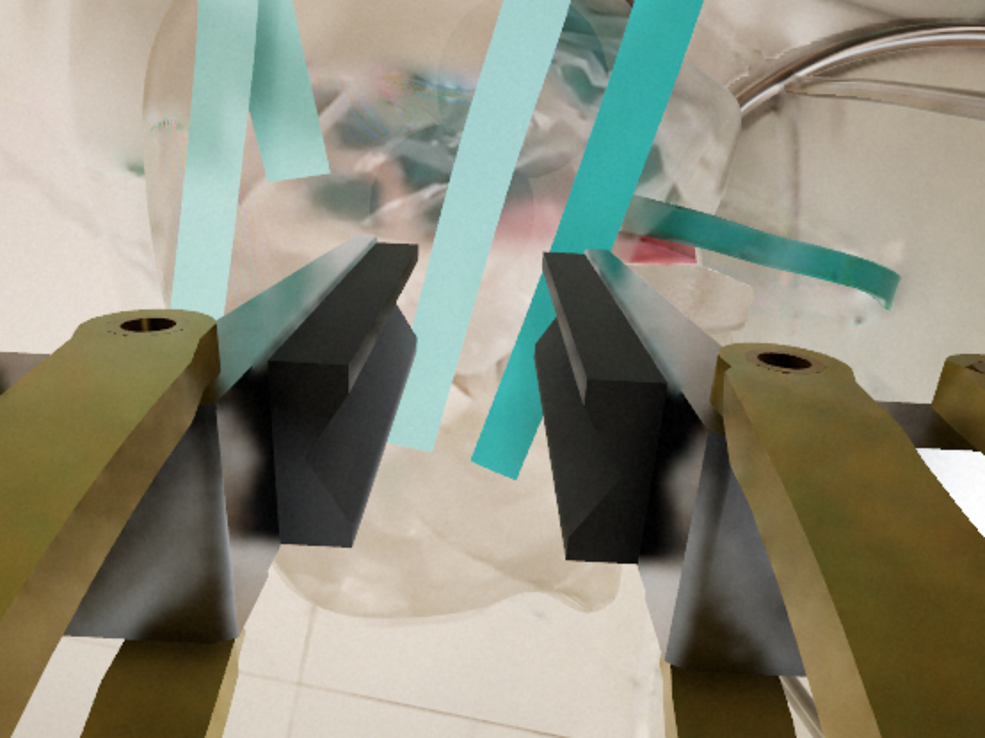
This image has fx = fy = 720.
<question>What is the up/down distance the TCP must travel in the tool frame to align with the teal strip at (653, 73)? I need it in inches. Use a full sentence.</question>
<answer>To bring the jaws onto the teal strip at (653, 73) vertically in the wrist view, the gripper should travel 1.6 inches up.</answer>
<question>How far is the teal strip at (653, 73) laterally from where the fingertips are? I need it in inches. Use a full sentence.</question>
<answer>Measured sideways from the fingers, the position of the teal strip at (653, 73) is 1.6 inches right.</answer>
<question>What move in the gripper's own frame would carry the fingertips to the metal stool at (808, 66)? I need it in inches. Use a full sentence.</question>
<answer>In the end effector's own frame, reaching the metal stool at (808, 66) takes a move of 7.4 inches right, 2.3 inches up and 13.8 inches forward.</answer>
<question>I'm the arm. In my wrist camera, how far is the point at (614, 139) above or below where I'm pointing? I need it in inches. Use a full sentence.</question>
<answer>The up/down move of the end effector in its own frame that lines it up with the point at (614, 139) is 1.0 inches up.</answer>
<question>left or right of the jaws: the light blue strip at (445, 290)
Use a full sentence.</question>
<answer>The light blue strip at (445, 290) is positioned to the gripper's left.</answer>
